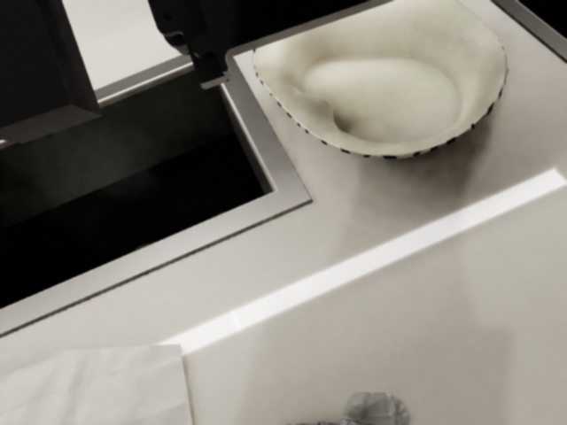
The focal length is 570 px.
<question>In this image, which is closer: the surface at (297, 276) or the surface at (240, 172)?</question>
<answer>Should be the surface at (297, 276).</answer>
<question>Find the real distance, not the image one, between the surface at (351, 109) and the surface at (89, 146). [inches]</question>
<answer>Somewhere around 8.6 in.</answer>
<question>In terms of depth, which comes first from the camera: the surface at (89, 146) or the surface at (487, 234)?</question>
<answer>The surface at (487, 234).</answer>
<question>What depth would a depth sensor at the camera report for the surface at (502, 0) in inches?</question>
<answer>16.1 in from the camera.</answer>
<question>Can you measure the surface at (297, 276) to the surface at (487, 234) in inches?</question>
<answer>Somewhere around 4.1 in.</answer>
<question>Need depth of the surface at (551, 35) from the camera. [inches]</question>
<answer>The depth is 14.8 in.</answer>
